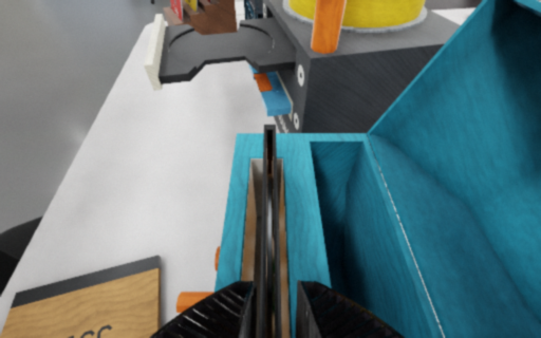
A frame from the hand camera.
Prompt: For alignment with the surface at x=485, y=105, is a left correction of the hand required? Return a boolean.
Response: false

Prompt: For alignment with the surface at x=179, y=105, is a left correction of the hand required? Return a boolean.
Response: true

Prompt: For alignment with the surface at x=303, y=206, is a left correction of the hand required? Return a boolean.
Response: false

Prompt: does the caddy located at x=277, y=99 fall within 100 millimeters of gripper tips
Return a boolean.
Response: false

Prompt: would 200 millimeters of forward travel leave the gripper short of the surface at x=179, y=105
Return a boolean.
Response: true

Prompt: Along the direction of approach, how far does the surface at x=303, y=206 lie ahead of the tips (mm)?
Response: approximately 58 millimeters

